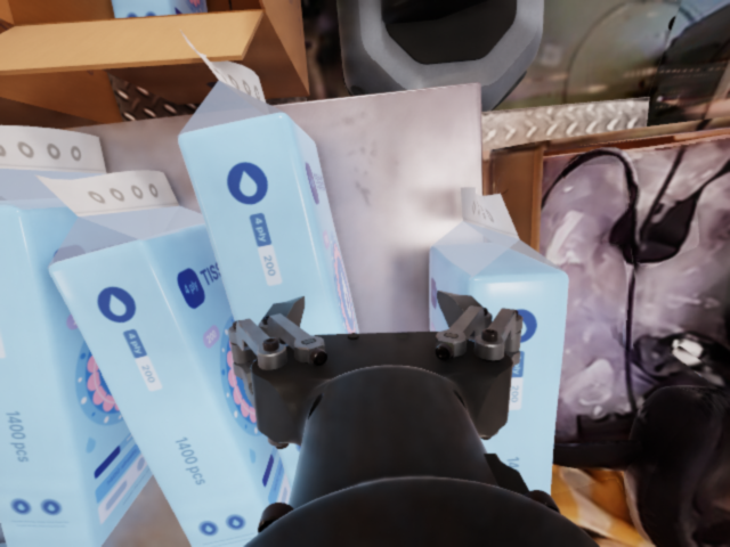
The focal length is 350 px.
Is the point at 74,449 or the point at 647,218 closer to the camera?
the point at 74,449

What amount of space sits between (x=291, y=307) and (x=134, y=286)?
6.40 inches

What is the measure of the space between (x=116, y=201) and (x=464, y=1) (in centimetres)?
80.6

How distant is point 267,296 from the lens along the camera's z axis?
0.899 feet

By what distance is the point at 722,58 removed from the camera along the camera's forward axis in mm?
853

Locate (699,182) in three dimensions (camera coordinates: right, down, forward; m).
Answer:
(0.352, -0.095, 0.364)

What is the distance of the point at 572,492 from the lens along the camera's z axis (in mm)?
372

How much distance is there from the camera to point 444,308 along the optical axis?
0.21m

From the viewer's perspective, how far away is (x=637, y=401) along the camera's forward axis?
15.46 inches

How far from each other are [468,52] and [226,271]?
85.6 cm

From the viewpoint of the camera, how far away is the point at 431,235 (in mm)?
429

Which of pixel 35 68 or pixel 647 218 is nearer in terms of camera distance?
pixel 35 68

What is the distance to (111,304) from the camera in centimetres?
27.3

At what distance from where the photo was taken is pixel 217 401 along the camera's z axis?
30.3 centimetres

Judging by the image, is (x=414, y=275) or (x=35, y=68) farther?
(x=414, y=275)

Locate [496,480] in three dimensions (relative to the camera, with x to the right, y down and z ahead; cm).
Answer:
(2.6, 4.0, 6.8)

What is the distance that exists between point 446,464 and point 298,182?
0.741ft
